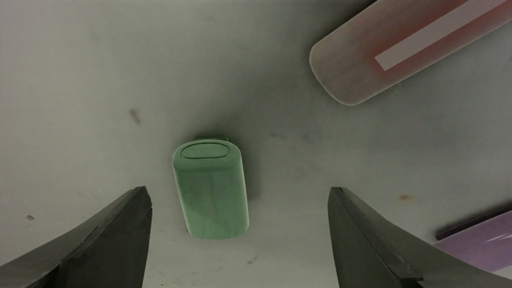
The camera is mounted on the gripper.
lateral offset of the green pen cap at 202,193 from the gripper fingers, in cm? -> 1.2 left
How much do the fingers need to go left or right to get in line with the spot at pixel 109,121, in cm? -> 4.4 left
Tell me which way, left or right, the TCP should go for the spot at pixel 152,77. -> left
How far is the green pen cap at 202,193 from me, looking through this camera, in cm? -> 16.1
Operator question: is the spot at pixel 46,13 to the gripper's left in this view? Reply YES or NO. -> YES
